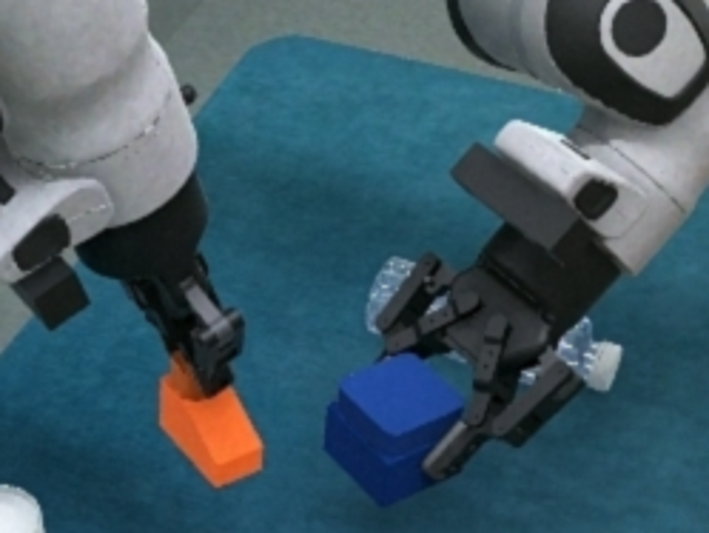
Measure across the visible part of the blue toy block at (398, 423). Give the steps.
True size ≈ 8.4 cm
Endpoints: (347, 475), (443, 379)
Size in pixels = sqrt((443 - 347)^2 + (475 - 379)^2) = 136 px
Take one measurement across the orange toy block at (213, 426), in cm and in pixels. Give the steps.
True size ≈ 7.6 cm
Endpoints: (168, 375), (254, 473)
Size in pixels = sqrt((254 - 168)^2 + (473 - 375)^2) = 130 px
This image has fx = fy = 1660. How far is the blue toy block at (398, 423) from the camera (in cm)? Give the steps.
Depth = focal length * true size / size in pixels = 1660 * 8.4 / 136 = 102.5 cm
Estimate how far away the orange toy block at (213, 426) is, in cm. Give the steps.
Depth = focal length * true size / size in pixels = 1660 * 7.6 / 130 = 97.0 cm
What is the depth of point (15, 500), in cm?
100.3
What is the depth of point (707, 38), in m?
0.93
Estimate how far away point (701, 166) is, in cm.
97.4
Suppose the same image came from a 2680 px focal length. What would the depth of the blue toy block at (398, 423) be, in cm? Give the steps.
Depth = focal length * true size / size in pixels = 2680 * 8.4 / 136 = 165.5 cm
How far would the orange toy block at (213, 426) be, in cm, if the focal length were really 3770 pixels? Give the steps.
Depth = focal length * true size / size in pixels = 3770 * 7.6 / 130 = 220.4 cm
